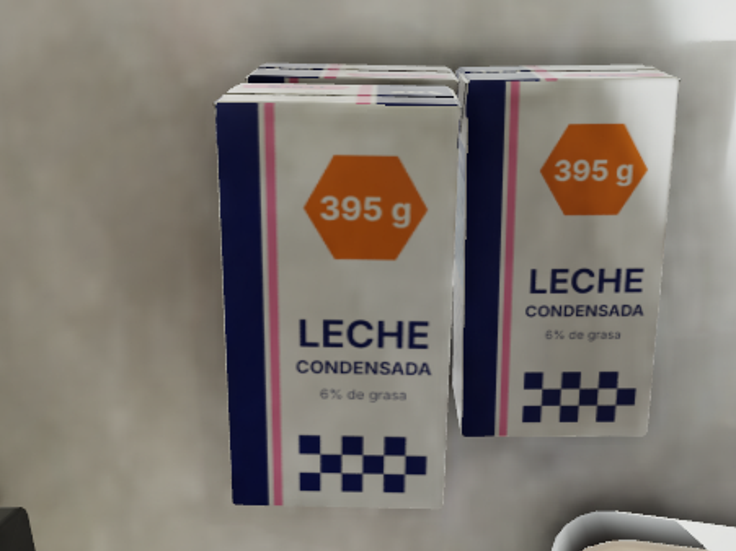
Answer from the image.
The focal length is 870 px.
Tell me the distance from the camera to the spot at (408, 238).
1) 0.23 metres 2) 0.11 metres
1
Estimate the camera's range to the white blue carton @ (340, 436).
1) 0.16 metres 2) 0.25 metres
2
From the camera's point of view, which is nearer: the spot at (299, 186) or the spot at (660, 512)?
1) the spot at (660, 512) 2) the spot at (299, 186)
2
